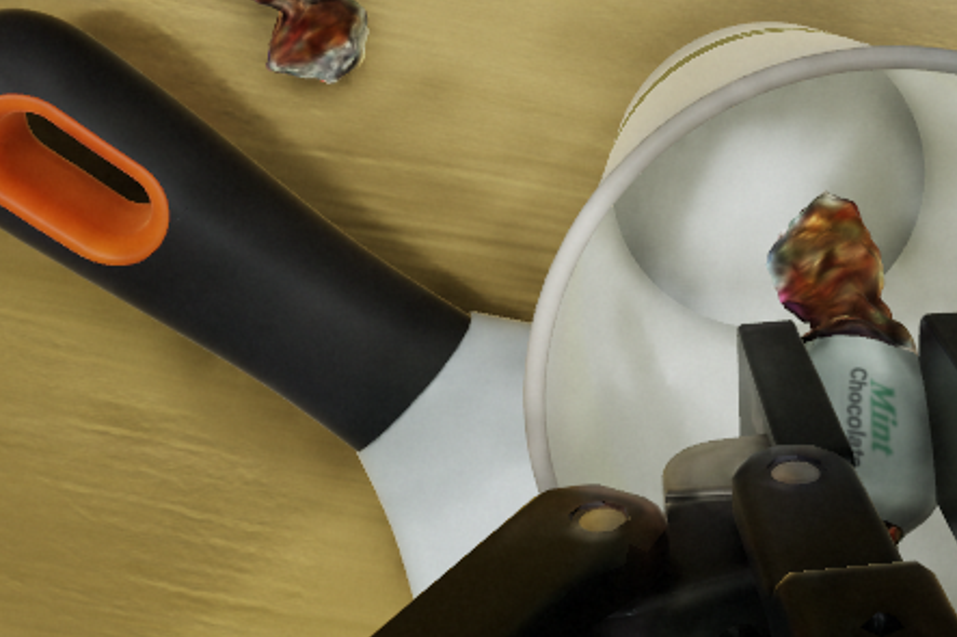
- forward reach from the gripper tips to the white brush @ <178, 264>: 0.068m
- TCP lateral offset to the white brush @ <178, 264>: 0.103m left
